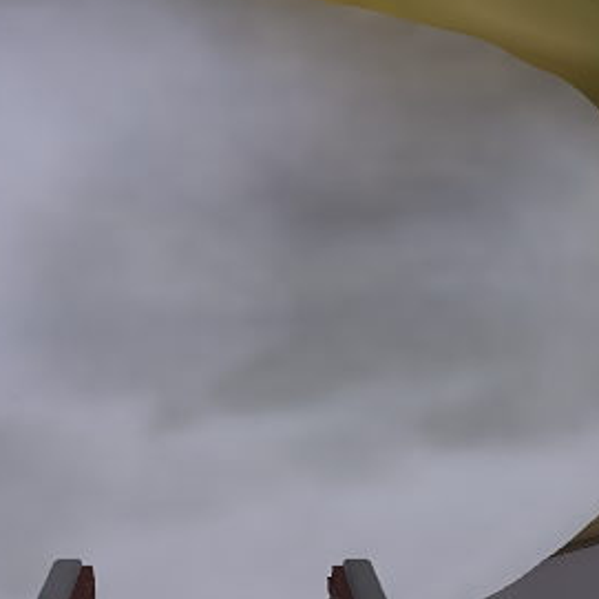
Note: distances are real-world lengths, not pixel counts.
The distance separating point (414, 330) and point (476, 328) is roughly 0.01 meters.
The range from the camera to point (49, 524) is 0.18 meters.
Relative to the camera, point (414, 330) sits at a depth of 0.12 meters.
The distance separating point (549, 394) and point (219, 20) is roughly 0.11 meters.
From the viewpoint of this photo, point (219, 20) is 0.12 meters away.
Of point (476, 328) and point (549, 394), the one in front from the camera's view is point (476, 328).
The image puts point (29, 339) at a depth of 0.13 meters.
